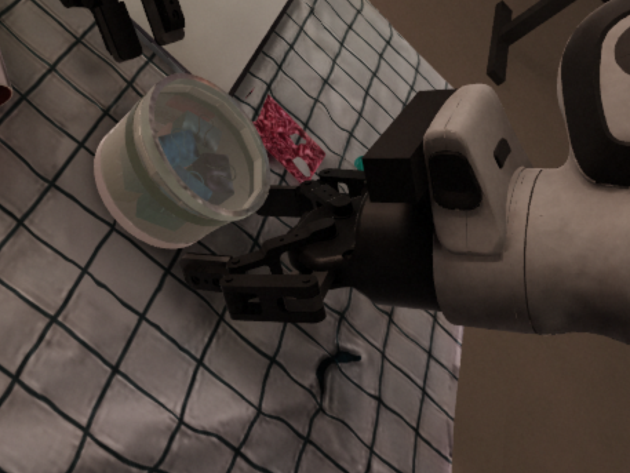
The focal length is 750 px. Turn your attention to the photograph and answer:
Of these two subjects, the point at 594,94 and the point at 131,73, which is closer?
the point at 594,94

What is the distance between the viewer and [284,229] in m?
0.580

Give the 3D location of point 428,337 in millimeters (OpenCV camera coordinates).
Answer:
(95, 84, 651)

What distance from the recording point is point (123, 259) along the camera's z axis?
0.463 metres

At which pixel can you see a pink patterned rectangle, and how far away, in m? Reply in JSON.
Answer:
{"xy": [275, 128], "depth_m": 0.626}

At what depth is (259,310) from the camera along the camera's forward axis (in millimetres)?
430

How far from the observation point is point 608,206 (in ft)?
1.190

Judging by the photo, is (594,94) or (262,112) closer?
(594,94)

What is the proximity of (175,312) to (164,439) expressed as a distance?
0.081 meters

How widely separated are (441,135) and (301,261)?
0.122 m

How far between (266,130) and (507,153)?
0.879ft

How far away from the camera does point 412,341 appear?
2.086ft

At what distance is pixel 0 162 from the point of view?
0.429 metres

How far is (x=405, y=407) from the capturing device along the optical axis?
59.2cm

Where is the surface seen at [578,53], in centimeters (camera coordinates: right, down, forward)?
(13.0, -9.2, 38.0)

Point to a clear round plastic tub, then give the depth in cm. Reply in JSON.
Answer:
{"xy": [120, 163], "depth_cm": 45.1}

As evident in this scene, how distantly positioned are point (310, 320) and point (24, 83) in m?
0.240

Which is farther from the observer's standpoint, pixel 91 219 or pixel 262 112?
pixel 262 112

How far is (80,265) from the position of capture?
1.444 feet
